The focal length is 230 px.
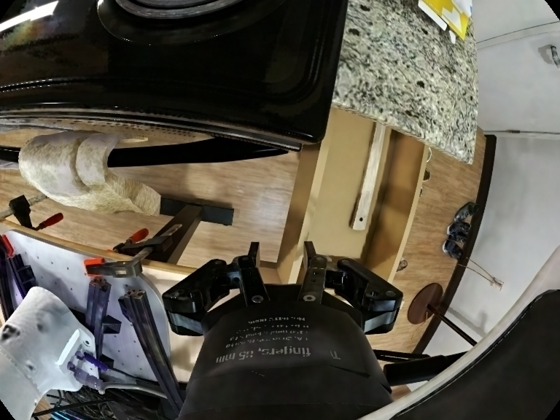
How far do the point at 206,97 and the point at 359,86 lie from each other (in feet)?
0.55

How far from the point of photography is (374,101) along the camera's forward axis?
22.7cm

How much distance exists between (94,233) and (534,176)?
2.75 m

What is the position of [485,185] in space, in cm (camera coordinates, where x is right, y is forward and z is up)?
(162.2, 132.2, 19.2)

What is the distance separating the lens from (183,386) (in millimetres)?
344

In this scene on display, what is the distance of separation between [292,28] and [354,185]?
0.900 ft

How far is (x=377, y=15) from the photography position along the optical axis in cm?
20.2

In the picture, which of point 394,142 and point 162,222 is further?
point 162,222

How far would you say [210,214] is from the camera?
996mm

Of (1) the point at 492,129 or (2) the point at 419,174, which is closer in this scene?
(2) the point at 419,174

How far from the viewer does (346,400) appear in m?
0.04

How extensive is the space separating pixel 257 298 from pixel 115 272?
10.07 inches

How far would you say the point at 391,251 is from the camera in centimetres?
34.6

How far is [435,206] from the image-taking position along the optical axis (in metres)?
1.32

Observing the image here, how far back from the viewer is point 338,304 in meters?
0.11

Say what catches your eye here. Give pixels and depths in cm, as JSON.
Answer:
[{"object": "pale wooden utensil", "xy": [362, 203], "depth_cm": 37.1}, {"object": "stove burner coil", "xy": [179, 14], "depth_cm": 11.8}, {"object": "cream towel", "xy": [80, 156], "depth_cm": 18.0}, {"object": "dark shoe", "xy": [467, 209], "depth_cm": 132.8}]

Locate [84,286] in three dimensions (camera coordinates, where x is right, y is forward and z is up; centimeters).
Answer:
(-31.8, 27.2, -12.4)

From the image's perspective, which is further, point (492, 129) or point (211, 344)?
point (492, 129)
